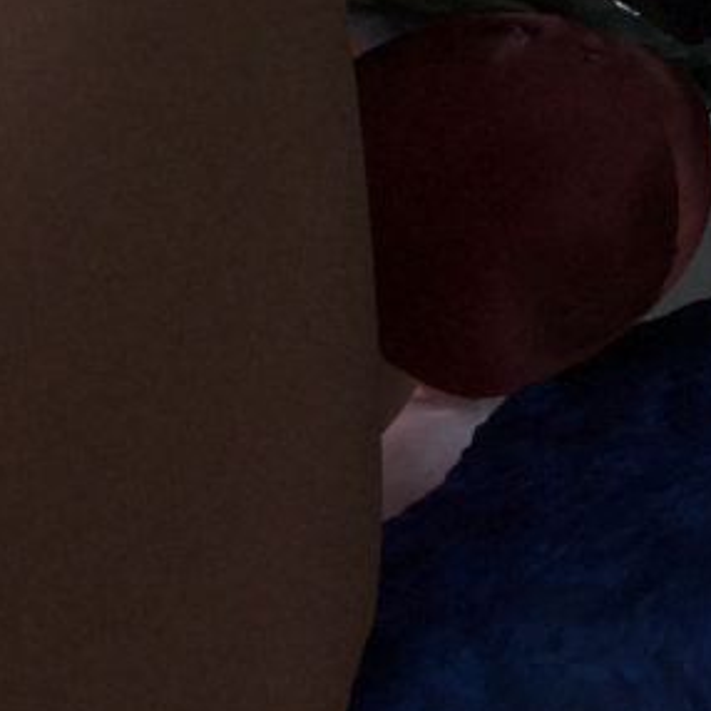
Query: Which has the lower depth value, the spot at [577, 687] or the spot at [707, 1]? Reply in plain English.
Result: Pretty sure it's the spot at [577, 687].
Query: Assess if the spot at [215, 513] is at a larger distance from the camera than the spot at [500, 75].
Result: Nope
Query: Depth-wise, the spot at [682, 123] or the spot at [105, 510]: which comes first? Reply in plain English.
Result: The nearer one is the spot at [105, 510].
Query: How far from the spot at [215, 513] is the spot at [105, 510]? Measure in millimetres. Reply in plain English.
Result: Around 5 millimetres, point to point.
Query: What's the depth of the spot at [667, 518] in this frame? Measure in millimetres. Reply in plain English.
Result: 49 millimetres from the camera.
